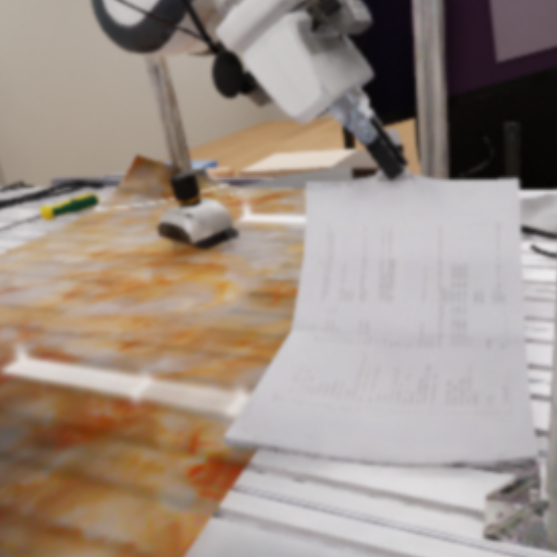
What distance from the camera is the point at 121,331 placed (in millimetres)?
615

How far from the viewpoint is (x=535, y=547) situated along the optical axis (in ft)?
0.991

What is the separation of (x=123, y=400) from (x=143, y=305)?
18.7 cm

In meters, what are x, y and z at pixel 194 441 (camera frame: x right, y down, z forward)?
(-0.057, 0.117, 0.433)

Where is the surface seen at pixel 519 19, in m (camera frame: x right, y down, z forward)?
(0.282, -0.302, 0.603)

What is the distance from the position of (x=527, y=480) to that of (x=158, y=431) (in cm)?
26.8

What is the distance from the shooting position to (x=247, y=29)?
427 mm

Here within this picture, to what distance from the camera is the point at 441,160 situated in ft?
2.053

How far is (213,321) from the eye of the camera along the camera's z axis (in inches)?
23.78

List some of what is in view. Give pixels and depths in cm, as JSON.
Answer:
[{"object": "printed paper sheet", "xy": [404, 249], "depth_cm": 52.5}, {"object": "silver half-cylinder block", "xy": [192, 231], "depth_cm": 77.9}]

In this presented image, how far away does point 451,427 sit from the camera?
388 mm

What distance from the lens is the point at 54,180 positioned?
1.319m

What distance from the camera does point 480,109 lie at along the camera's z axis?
4.161ft
